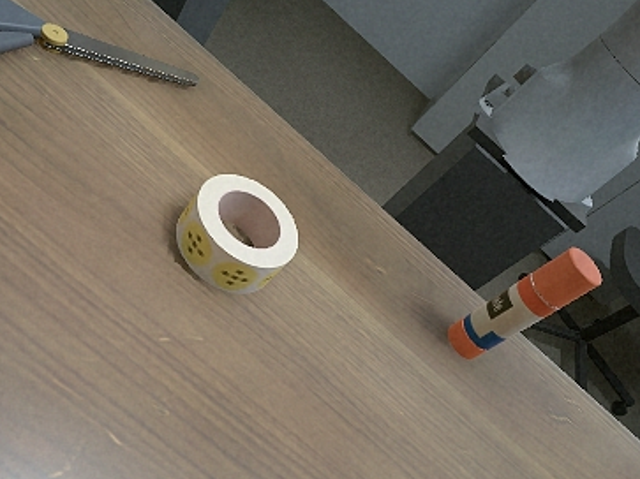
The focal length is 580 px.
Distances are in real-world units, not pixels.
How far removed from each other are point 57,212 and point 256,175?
5.57 inches

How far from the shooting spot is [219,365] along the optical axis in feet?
0.926

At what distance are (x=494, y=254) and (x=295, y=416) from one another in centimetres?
47.6

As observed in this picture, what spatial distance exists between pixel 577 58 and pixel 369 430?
0.491m

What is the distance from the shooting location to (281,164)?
409 millimetres

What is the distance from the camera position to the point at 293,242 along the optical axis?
0.325 metres

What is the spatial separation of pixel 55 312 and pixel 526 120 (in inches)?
21.43

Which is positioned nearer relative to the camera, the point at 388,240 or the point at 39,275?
the point at 39,275

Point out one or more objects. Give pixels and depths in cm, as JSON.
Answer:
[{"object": "orange glue stick", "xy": [492, 330], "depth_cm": 38.1}, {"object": "white tape roll", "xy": [258, 205], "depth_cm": 33.3}]

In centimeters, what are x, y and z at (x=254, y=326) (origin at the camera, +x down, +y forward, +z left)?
(4.7, 31.0, 3.5)

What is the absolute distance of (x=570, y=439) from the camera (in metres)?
0.422

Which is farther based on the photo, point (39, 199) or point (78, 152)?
point (78, 152)

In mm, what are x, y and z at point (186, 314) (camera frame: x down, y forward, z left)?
(38, 288, 68)

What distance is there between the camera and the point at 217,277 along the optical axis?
303 millimetres

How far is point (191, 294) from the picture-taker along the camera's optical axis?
29.7 cm

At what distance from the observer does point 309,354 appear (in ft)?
1.053

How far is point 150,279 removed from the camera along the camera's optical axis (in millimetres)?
288

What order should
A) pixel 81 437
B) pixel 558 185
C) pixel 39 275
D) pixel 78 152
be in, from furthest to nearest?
pixel 558 185 → pixel 78 152 → pixel 39 275 → pixel 81 437
